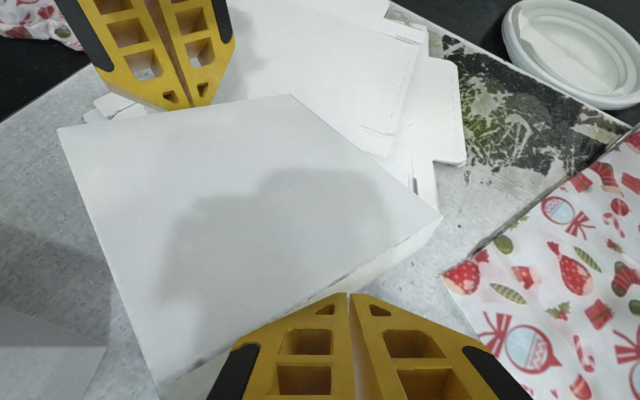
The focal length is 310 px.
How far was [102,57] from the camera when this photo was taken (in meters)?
0.113

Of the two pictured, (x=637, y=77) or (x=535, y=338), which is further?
(x=637, y=77)

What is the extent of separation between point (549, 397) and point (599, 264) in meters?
0.091

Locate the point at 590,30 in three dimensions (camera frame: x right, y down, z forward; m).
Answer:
(0.293, -0.184, 0.340)

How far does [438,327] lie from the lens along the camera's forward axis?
0.074 meters

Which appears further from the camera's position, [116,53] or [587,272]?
[587,272]

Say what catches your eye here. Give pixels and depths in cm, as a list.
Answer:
- white cardboard box (260, 241): 9.3 cm
- flat white cardboard (427, 98): 23.4 cm

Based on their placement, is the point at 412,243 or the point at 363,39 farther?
the point at 363,39

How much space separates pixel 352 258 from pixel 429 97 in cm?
18.4

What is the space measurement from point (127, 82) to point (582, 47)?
0.427 metres

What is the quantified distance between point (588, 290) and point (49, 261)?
301 millimetres

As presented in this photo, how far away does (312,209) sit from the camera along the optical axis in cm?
10.7

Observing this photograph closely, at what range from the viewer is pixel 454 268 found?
185 mm

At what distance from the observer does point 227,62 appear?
0.138 metres

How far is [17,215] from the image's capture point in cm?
17.0

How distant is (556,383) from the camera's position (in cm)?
16.2

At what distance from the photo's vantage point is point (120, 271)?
78 millimetres

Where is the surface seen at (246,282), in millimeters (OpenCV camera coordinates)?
(-19, 22, 82)
